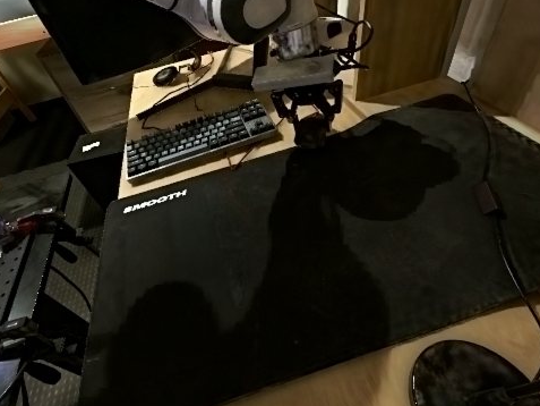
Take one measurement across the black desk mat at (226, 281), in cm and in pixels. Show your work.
Physical size ~ 61.9 cm
Endpoints: (88, 331), (475, 193)
Apparent size = sqrt((475 - 88)**2 + (331 - 193)**2) = 411 px
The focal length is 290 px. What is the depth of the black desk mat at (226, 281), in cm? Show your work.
Distance from the camera = focal length * physical size / apparent size = 290 * 61.9 / 411 = 43.7 cm
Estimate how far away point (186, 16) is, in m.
0.485
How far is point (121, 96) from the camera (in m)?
1.971
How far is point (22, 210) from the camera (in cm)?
69.4
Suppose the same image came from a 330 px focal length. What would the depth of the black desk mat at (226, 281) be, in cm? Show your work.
Distance from the camera = focal length * physical size / apparent size = 330 * 61.9 / 411 = 49.7 cm
